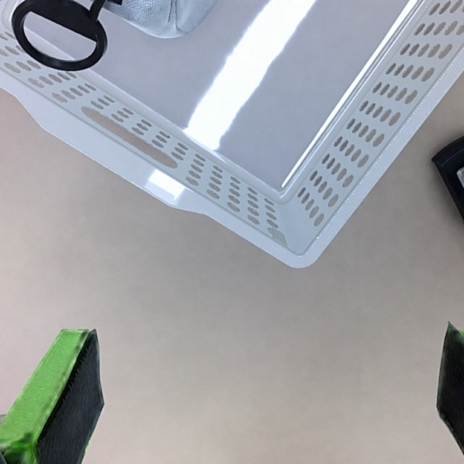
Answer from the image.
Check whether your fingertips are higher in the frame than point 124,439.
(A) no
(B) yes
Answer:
B
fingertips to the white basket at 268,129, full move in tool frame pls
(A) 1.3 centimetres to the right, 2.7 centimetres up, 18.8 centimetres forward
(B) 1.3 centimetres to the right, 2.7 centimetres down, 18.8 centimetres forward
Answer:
A
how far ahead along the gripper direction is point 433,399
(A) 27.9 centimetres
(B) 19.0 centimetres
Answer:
B
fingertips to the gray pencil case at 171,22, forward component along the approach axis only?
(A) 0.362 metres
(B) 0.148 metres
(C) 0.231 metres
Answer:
B
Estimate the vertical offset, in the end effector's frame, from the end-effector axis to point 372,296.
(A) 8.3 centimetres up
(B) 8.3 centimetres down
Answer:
B
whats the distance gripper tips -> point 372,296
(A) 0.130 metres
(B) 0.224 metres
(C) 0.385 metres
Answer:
B
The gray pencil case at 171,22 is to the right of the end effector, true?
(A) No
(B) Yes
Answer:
A
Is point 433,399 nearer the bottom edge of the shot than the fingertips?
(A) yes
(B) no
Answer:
A
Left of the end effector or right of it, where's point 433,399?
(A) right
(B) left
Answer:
A
